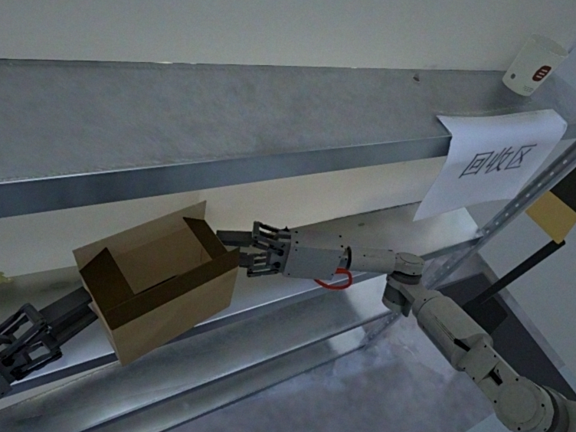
Input: Which is nearer to the camera, would you say: the surface at column 63, row 342 or the white paper cup at column 527, row 70?
Output: Closer: the surface at column 63, row 342
Input: How much deeper does the brown cardboard box at column 175, row 250 sit in the image than the surface at column 122, row 306? (in centimetres) Round it.
Output: That's about 17cm.
Input: The surface at column 440, row 118 vs the surface at column 297, row 268: is the first one farther from the camera?
Output: no
Input: Check if the surface at column 328, row 288 is closer to camera than the surface at column 309, row 248.
Output: no
Input: Tell me the distance from the camera to the surface at column 453, row 201. (in centimetres) Round it.
Output: I'd say 63cm.
Input: how far away is the brown cardboard box at column 175, row 250 from the white paper cup at column 527, row 70
(in centimetres) Round it.
Output: My estimate is 67cm.
Input: Distance, the surface at column 309, row 248 to the surface at column 453, row 201? (in centimetres) Round it.
Output: Roughly 26cm.
